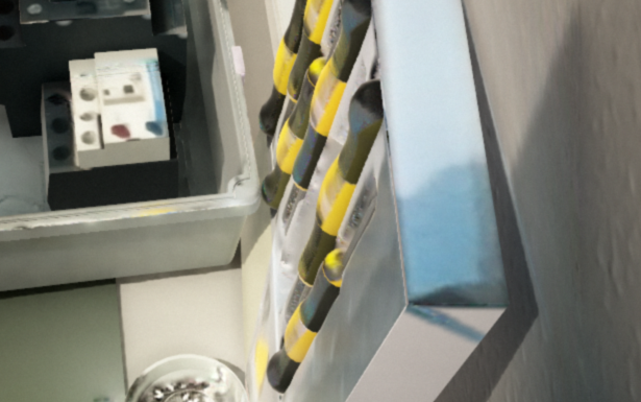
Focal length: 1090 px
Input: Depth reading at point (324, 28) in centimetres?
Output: 35.9 centimeters
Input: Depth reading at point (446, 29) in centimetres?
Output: 28.7 centimeters
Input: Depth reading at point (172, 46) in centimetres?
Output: 46.8 centimeters
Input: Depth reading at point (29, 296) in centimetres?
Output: 48.5 centimeters
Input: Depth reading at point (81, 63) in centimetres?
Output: 46.2 centimeters
